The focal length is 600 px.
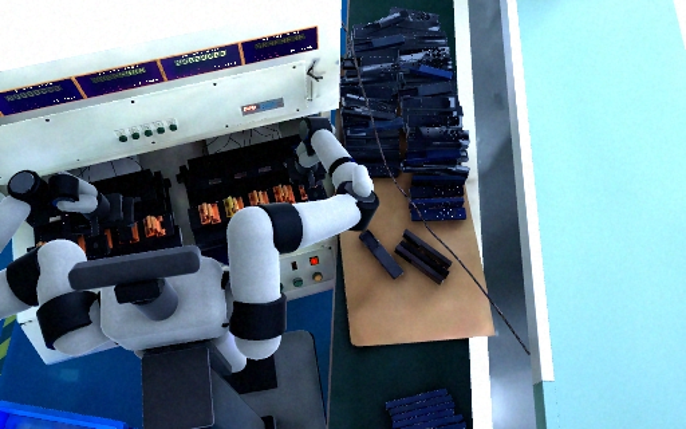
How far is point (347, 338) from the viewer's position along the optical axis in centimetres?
152.7

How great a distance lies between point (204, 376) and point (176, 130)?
68.8 cm

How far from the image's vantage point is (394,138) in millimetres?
1699

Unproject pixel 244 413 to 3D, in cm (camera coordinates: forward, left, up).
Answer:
(139.8, 23.0, -46.5)

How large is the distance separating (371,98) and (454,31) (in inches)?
17.68

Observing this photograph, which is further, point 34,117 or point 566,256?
point 34,117

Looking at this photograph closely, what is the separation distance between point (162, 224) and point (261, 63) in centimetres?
54.7

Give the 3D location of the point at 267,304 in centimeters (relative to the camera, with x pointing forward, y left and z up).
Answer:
(96.6, 12.2, -14.6)

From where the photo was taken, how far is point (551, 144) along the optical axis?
124.5 centimetres

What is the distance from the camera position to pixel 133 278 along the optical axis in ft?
2.716

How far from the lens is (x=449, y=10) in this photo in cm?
199.3

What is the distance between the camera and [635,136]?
1.257m

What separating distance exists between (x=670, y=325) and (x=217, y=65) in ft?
3.372

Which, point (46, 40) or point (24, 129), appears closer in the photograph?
point (46, 40)

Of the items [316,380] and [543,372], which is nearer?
[543,372]

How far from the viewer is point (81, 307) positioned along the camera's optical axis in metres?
0.960

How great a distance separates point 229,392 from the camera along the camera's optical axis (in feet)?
3.983
